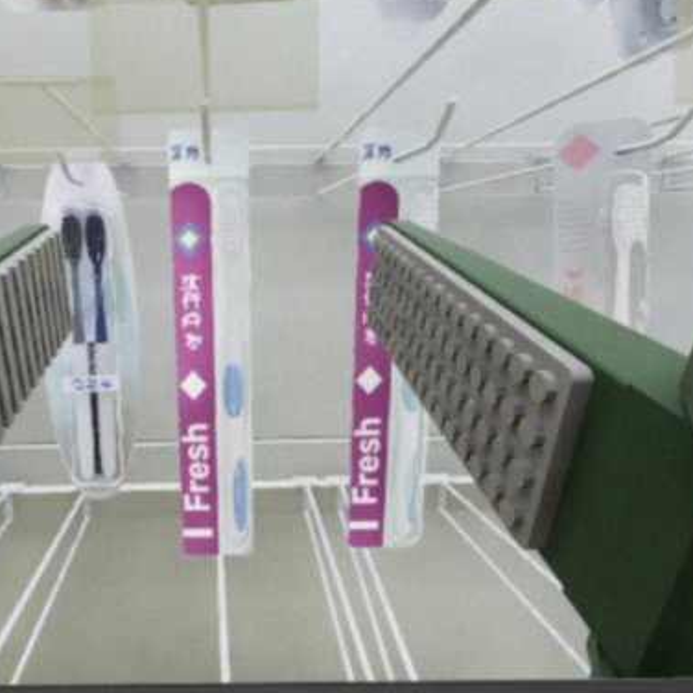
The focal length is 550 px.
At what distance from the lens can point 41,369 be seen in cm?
8.7

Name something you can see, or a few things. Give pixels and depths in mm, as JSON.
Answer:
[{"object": "magenta toothbrush pack", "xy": [209, 305], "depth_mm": 290}]

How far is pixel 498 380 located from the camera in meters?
0.069

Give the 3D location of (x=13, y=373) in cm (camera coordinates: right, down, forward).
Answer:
(-5.2, 0.4, 7.4)

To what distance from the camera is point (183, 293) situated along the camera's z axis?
28.5 centimetres

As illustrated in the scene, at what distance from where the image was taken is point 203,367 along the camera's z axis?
296 mm

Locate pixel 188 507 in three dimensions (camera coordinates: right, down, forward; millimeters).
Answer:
(-97, 96, 310)

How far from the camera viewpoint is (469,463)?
2.94 inches

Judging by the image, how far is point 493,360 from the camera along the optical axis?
68 mm

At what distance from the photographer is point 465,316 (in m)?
0.075

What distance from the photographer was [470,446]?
7.5 cm

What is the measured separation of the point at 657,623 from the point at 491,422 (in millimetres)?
25
